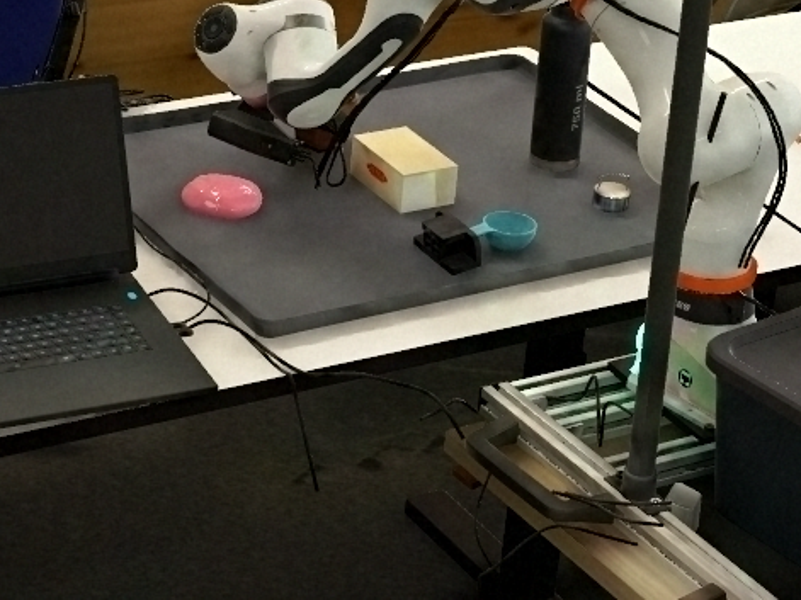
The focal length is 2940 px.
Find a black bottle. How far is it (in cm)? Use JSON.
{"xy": [548, 123], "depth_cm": 409.8}
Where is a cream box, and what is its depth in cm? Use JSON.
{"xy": [378, 164], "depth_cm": 399.0}
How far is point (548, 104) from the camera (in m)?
4.087
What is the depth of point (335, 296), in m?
3.730
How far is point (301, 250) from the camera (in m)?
3.835
